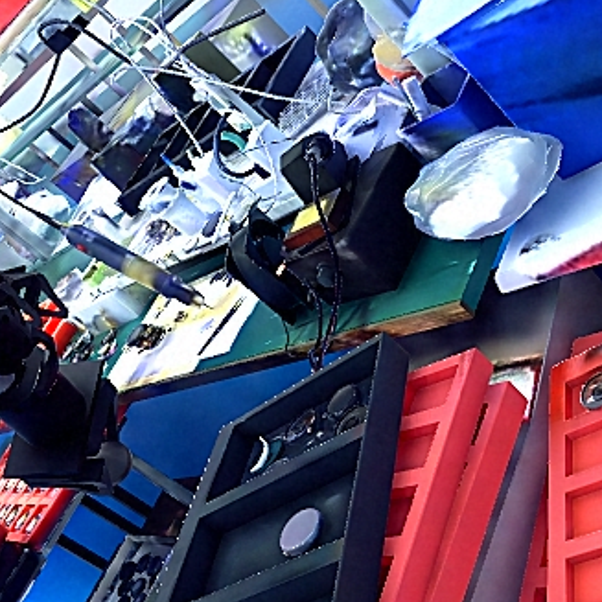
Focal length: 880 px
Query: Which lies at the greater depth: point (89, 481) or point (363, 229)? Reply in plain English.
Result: Of point (89, 481) and point (363, 229), the one with the larger depth is point (363, 229).
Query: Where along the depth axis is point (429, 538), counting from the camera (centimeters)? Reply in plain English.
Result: The picture puts point (429, 538) at a depth of 71 centimetres.
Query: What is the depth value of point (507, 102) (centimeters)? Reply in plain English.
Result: The distance from the camera to point (507, 102) is 86 centimetres.
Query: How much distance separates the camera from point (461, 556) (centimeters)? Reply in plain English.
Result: From where the picture was taken, point (461, 556) is about 71 centimetres away.
